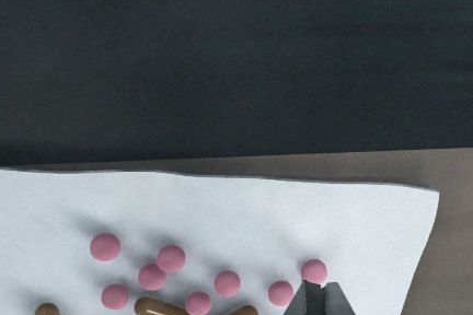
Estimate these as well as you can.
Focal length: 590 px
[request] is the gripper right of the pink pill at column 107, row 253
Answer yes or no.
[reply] yes
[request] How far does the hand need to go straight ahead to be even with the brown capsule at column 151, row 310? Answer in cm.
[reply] 1.6
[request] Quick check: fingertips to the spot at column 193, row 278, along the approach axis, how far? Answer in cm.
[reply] 2.2
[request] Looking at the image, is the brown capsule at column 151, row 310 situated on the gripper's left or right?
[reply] left
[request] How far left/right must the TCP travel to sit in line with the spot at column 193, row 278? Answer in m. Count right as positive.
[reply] -0.038
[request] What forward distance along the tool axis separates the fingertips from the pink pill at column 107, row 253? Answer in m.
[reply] 0.017
